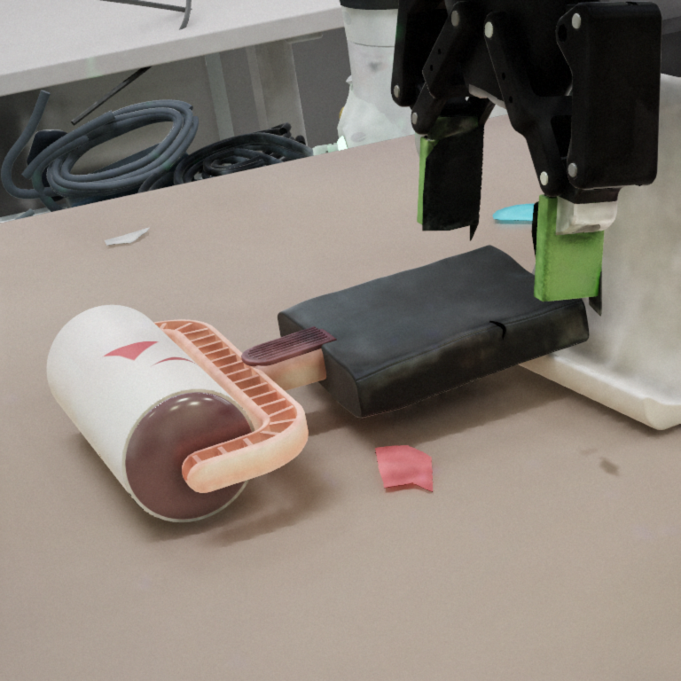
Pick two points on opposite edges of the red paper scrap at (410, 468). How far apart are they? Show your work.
Physical size ~ 1.8 cm
Opposite edges: (378, 468), (431, 468)
Size in pixels = 431 - 378 = 53 px
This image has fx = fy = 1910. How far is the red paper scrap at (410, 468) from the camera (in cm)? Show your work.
Depth = focal length * physical size / size in pixels = 1910 * 1.8 / 53 = 64.9 cm
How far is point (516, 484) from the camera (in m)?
0.611
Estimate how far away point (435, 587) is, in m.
0.557
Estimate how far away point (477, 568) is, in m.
0.564
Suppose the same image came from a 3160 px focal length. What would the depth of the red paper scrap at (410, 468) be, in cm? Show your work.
Depth = focal length * physical size / size in pixels = 3160 * 1.8 / 53 = 107.3 cm
